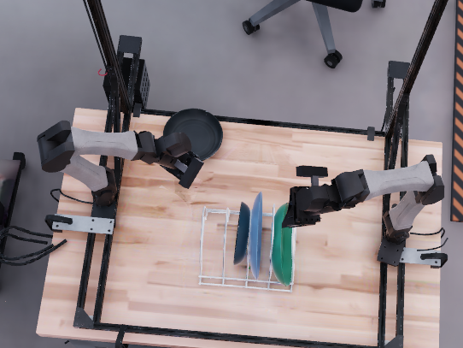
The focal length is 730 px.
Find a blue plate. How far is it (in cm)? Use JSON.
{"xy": [256, 228], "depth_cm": 203.4}
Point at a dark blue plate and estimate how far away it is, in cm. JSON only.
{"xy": [240, 241], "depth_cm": 211.0}
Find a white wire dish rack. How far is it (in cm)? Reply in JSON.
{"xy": [294, 241], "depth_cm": 209.8}
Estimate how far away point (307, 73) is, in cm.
339.1
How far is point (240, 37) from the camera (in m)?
3.433
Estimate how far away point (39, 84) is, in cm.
331.7
